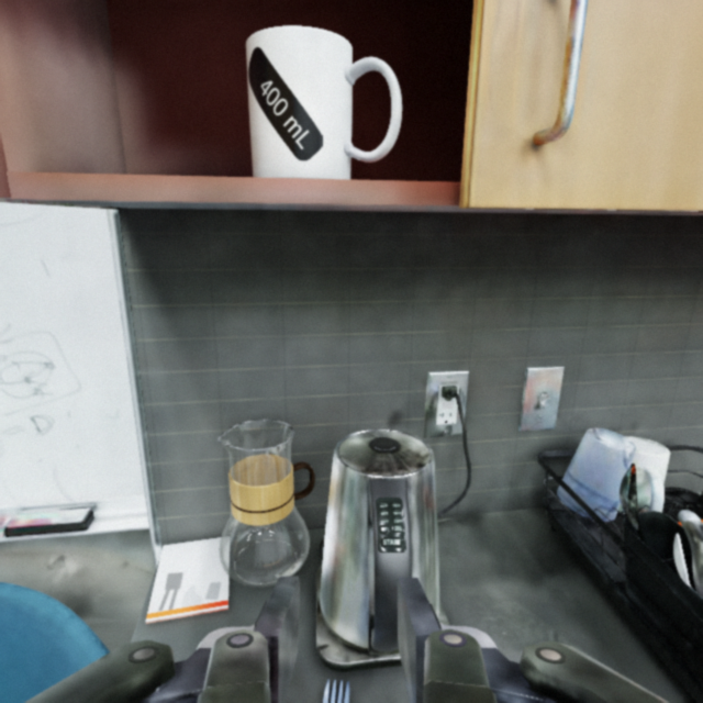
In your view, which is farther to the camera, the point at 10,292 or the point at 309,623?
the point at 10,292

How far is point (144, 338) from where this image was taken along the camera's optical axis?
629mm

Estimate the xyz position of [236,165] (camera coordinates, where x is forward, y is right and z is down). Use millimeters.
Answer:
(581, -147, -239)

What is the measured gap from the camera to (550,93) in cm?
33.5

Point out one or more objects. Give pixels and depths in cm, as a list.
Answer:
- glass coffee maker (258, 554): 61.2 cm
- whiteboard eraser (62, 517): 79.5 cm
- white mug (313, 145): 35.4 cm
- black dish rack (590, 510): 60.8 cm
- silver electric kettle (372, 513): 45.0 cm
- white picture card (196, 562): 67.4 cm

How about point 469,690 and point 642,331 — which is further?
point 642,331

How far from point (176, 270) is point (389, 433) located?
14.04 inches

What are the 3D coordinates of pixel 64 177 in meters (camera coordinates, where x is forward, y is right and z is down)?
(0.320, -0.203, -0.123)

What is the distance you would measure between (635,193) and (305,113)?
271 millimetres

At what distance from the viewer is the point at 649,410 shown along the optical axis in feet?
2.614

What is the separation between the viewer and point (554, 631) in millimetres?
572

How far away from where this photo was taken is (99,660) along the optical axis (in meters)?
0.090

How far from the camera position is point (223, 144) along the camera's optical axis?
57.2 centimetres

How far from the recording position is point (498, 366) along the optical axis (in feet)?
2.383

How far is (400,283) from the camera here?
664 mm

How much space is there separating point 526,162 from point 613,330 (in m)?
0.505

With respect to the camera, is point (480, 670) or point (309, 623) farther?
point (309, 623)

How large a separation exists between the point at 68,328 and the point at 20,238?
0.153 metres
